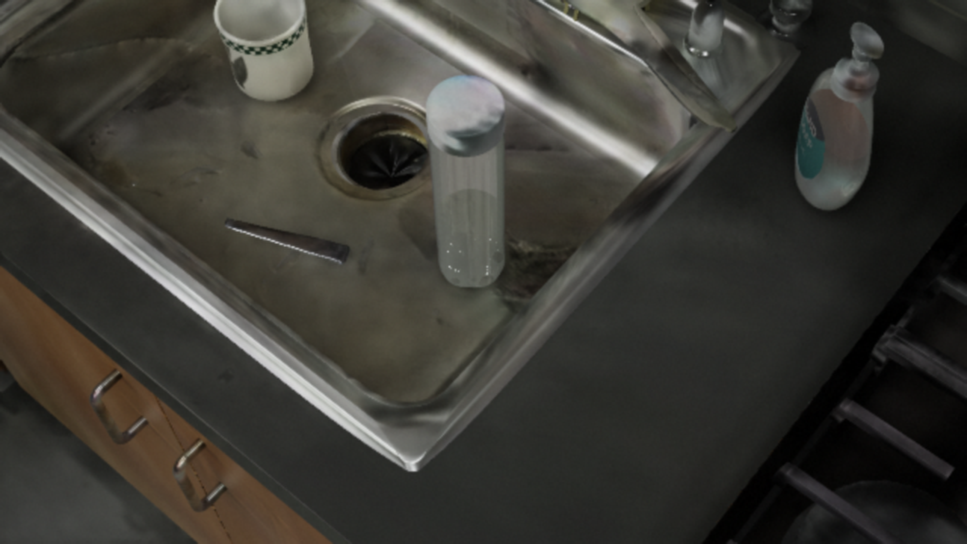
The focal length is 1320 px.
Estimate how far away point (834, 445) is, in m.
0.832
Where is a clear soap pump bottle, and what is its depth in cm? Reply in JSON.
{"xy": [831, 148], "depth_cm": 93.1}
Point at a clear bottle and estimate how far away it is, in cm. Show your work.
Position in the image: (481, 183)
Edge pixels: (434, 210), (504, 210)
Size in the image = 504 − 434 = 70 px
Actual size ≈ 5.5 cm
Depth = focal length × actual size ÷ size in the image = 1320 × 5.5 ÷ 70 = 103.7 cm
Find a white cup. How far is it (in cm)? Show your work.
Position in the image: (256, 34)
Edge pixels: (226, 50), (310, 50)
Size in the image = 310 − 226 = 84 px
Actual size ≈ 7.8 cm
Depth = focal length × actual size ÷ size in the image = 1320 × 7.8 ÷ 84 = 122.6 cm
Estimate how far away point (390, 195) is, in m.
1.175
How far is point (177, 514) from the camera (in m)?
1.581
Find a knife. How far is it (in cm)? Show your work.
Position in the image: (327, 248)
Edge pixels: (225, 224), (348, 255)
Size in the image = √((348 − 225)² + (255 − 224)²) = 127 px
Actual size ≈ 11.4 cm
Depth = focal length × actual size ÷ size in the image = 1320 × 11.4 ÷ 127 = 118.5 cm
